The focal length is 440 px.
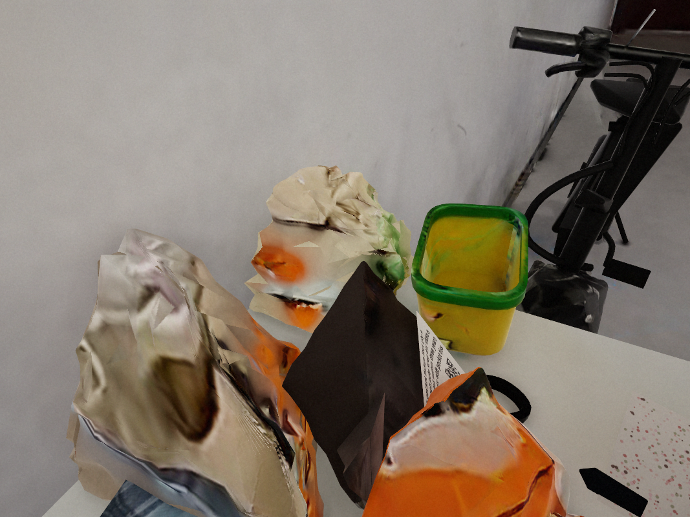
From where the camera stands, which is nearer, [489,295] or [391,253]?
[489,295]

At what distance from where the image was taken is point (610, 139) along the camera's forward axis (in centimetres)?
110.8

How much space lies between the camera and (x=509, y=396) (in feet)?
1.232

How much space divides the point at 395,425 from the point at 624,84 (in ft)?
3.775

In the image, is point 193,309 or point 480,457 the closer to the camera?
point 480,457

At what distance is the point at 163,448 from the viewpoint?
25.4cm

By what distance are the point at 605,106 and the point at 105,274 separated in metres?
1.189

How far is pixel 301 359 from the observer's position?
333mm

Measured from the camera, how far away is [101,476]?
1.107 feet

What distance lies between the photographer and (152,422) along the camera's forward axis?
266 mm

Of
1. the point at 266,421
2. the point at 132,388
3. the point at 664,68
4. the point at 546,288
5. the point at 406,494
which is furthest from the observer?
the point at 546,288

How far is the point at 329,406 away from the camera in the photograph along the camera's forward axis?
30.6 cm

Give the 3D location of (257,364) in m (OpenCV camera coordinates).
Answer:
(-0.067, 0.081, 0.340)

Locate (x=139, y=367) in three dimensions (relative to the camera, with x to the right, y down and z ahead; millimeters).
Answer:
(-130, 69, 285)

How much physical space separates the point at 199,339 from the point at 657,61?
809 millimetres

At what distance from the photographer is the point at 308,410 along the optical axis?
31.4cm

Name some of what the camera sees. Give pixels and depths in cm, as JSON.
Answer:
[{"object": "folding bicycle", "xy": [659, 107], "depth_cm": 95.9}, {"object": "yellow tub", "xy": [478, 258], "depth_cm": 47.8}]

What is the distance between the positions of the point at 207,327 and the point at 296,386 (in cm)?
7.6
